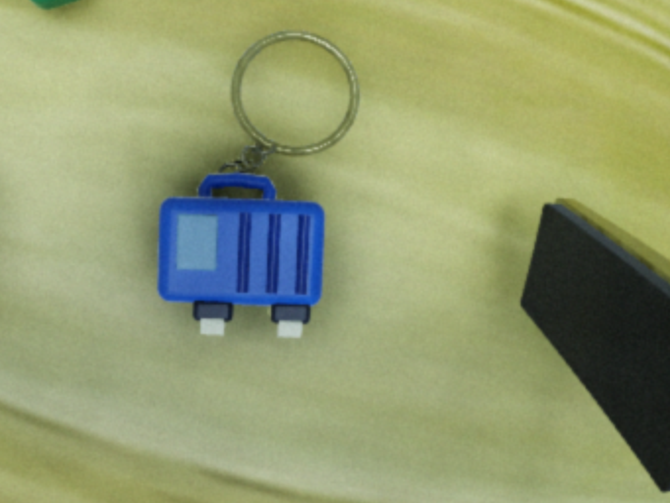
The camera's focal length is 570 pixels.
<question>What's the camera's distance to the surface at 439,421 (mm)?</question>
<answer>112</answer>
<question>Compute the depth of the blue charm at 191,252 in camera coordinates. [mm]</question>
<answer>93</answer>
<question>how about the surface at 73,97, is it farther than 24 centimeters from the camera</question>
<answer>No</answer>
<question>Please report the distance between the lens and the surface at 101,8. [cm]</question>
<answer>10</answer>
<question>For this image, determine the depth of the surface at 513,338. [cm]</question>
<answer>11</answer>
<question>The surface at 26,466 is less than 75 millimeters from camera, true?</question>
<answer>No</answer>
